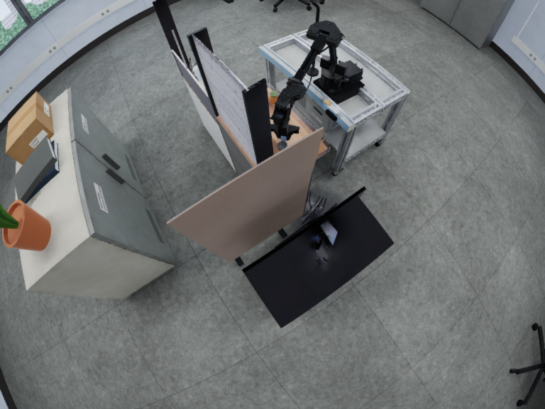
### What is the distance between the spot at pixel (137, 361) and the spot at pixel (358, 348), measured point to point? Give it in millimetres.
Roughly 1211 mm.

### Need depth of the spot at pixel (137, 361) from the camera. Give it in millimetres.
It's roughly 1095 mm from the lens.

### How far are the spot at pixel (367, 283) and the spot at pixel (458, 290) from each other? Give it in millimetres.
Roughly 601 mm.

